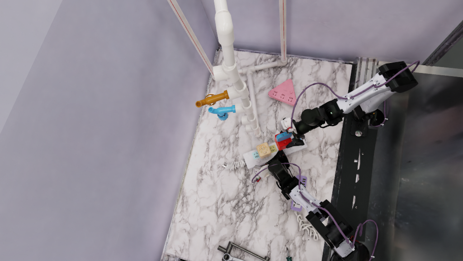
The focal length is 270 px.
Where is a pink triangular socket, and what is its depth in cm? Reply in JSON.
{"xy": [285, 96], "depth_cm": 137.3}
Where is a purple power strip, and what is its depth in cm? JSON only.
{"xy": [298, 208], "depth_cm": 122.4}
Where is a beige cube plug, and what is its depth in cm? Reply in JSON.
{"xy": [265, 150], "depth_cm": 126.3}
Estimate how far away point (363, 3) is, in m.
1.057
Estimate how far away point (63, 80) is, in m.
0.630
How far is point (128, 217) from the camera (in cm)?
99.4
